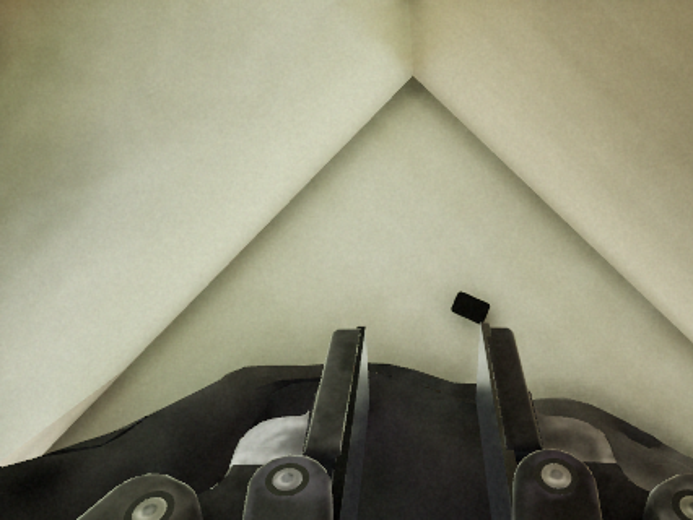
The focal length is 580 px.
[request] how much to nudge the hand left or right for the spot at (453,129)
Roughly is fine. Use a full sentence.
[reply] Lining my fingers up with the spot at (453,129) takes a sideways move of 1 cm right.
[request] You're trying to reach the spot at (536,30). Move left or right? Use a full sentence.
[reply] With respect to the fingers, the spot at (536,30) is located on the right.
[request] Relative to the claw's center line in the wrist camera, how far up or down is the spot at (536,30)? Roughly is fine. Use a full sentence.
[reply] According to the wrist camera, the spot at (536,30) sits relative to the claw's center line at 7 cm up.
